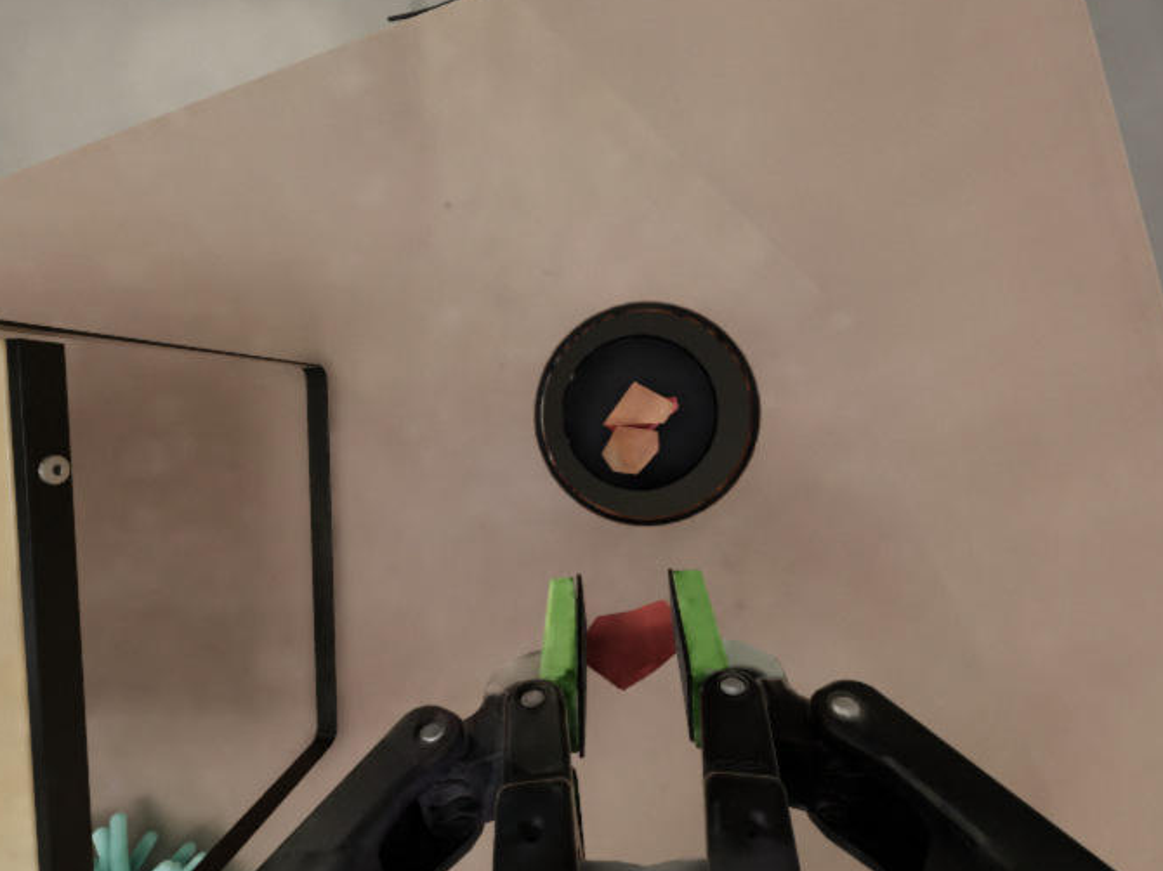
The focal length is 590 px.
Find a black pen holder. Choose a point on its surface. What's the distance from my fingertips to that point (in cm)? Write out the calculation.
Where the fingertips would meet: at (628, 609), depth ≈ 15.8 cm
Black pen holder: at (651, 353), depth ≈ 29.9 cm
Forward = object depth − fingertip depth = 29.9 − 15.8 = 14.1 cm
Right of the fingertips ≈ 2.5 cm
Down from the fingertips ≈ -9.0 cm
Total distance = √(forward² + right² + down²) = √(14.1² + 2.5² + (-9.0)²) = 16.9 cm
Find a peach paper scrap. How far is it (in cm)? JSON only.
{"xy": [644, 399], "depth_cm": 29.4}
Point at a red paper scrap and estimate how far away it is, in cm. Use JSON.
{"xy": [625, 644], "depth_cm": 15.7}
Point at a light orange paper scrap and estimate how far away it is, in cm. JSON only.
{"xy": [632, 445], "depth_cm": 29.3}
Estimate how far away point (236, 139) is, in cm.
31.3
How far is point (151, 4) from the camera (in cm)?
118.6
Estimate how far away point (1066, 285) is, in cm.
28.3
